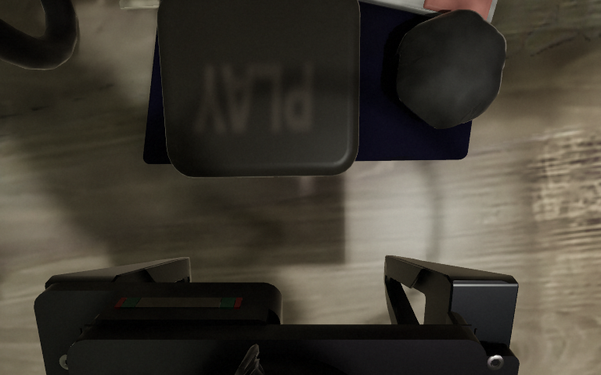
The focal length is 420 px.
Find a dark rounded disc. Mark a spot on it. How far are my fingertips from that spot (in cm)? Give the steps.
Where the fingertips would meet: pixel (288, 272), depth: about 20.5 cm
Dark rounded disc: pixel (444, 79), depth: about 18.3 cm
Ahead = object depth - fingertip depth = 18.3 - 20.5 = -2.2 cm
Right of the fingertips: about 6.8 cm
Down from the fingertips: about -8.9 cm
Total distance = sqrt(ahead^2 + right^2 + down^2) = sqrt((-2.2)^2 + 6.8^2 + (-8.9)^2) = 11.4 cm
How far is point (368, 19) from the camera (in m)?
0.204
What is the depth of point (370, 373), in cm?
10.3
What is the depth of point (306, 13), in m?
0.176
